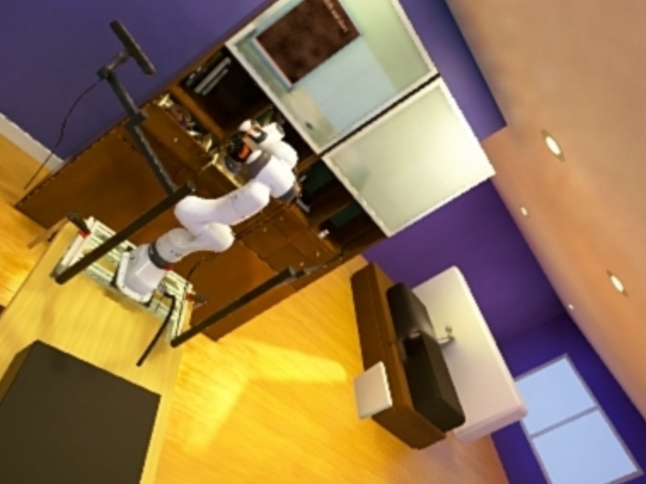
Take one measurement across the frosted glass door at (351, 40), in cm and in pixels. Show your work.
True size ≈ 73.9 cm
Edge pixels: (274, 102), (399, 3)
Size in pixels = √((399 − 274)² + (102 − 3)²) = 159 px
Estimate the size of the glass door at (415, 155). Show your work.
True size ≈ 74.0 cm
Edge pixels: (353, 194), (467, 124)
Size in pixels = √((467 − 353)² + (194 − 124)²) = 134 px
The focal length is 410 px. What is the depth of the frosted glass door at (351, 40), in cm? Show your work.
Distance from the camera = focal length × true size / size in pixels = 410 × 73.9 / 159 = 190.6 cm
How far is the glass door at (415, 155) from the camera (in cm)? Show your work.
Distance from the camera = focal length × true size / size in pixels = 410 × 74.0 / 134 = 226.4 cm
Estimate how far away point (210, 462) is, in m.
2.273
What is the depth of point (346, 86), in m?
2.002
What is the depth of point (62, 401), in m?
1.072
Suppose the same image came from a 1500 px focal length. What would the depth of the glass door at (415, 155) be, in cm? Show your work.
Distance from the camera = focal length × true size / size in pixels = 1500 × 74.0 / 134 = 828.4 cm
